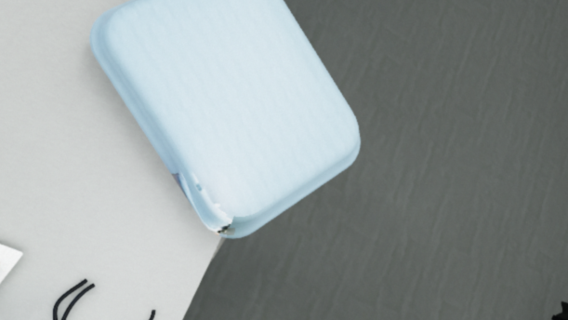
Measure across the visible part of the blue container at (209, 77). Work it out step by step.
Real span ≈ 26.5 cm
Opposite edges: (149, 140), (307, 38)
Span in the image = √((307 − 149)² + (140 − 38)²) = 188 px
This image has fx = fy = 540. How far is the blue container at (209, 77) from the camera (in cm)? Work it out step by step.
Distance from the camera = focal length × real span ÷ span in the image = 540 × 26.5 ÷ 188 = 76.1 cm
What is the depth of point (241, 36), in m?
0.754
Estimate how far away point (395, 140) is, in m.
2.137
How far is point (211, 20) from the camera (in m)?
0.742
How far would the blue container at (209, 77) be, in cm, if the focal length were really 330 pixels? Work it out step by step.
Distance from the camera = focal length × real span ÷ span in the image = 330 × 26.5 ÷ 188 = 46.5 cm
